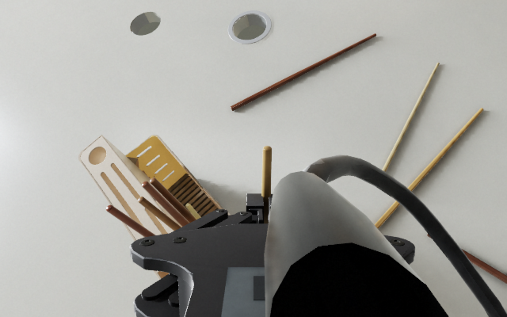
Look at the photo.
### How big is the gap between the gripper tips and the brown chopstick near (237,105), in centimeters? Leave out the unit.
37.4

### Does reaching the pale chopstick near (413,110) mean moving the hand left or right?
right

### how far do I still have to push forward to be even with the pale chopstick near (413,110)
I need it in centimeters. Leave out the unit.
31.7

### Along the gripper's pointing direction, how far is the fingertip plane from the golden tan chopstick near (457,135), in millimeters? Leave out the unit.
284

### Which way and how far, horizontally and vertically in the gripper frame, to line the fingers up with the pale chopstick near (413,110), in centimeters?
right 21.0; up 3.0

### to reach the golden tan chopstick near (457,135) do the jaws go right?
Yes.

